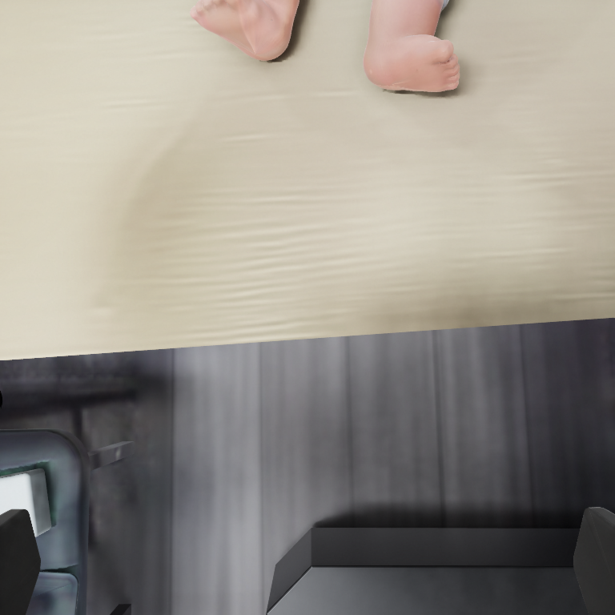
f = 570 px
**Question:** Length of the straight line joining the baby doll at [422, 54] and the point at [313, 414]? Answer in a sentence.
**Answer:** A straight line from the baby doll at [422, 54] to the point at [313, 414] would be 81.7 cm long.

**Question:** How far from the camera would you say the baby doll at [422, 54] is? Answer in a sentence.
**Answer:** The z-distance from the camera to the baby doll at [422, 54] is 30.2 cm.

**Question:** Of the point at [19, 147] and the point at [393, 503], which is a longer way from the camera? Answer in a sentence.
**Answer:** From the camera's viewpoint, the farther of the point at [19, 147] and the point at [393, 503] is the point at [393, 503].

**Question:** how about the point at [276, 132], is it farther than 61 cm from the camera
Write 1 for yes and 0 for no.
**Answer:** 0

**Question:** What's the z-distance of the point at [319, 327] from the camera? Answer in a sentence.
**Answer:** From the viewpoint of this photo, the point at [319, 327] is 33.6 cm away.

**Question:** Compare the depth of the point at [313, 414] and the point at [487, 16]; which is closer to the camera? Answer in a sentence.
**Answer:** Weighing the point at [313, 414] against the point at [487, 16] for camera distance, the nearer is the point at [487, 16].

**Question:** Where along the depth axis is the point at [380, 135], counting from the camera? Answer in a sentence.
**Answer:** The distance between the lens and the point at [380, 135] is 35.1 cm.

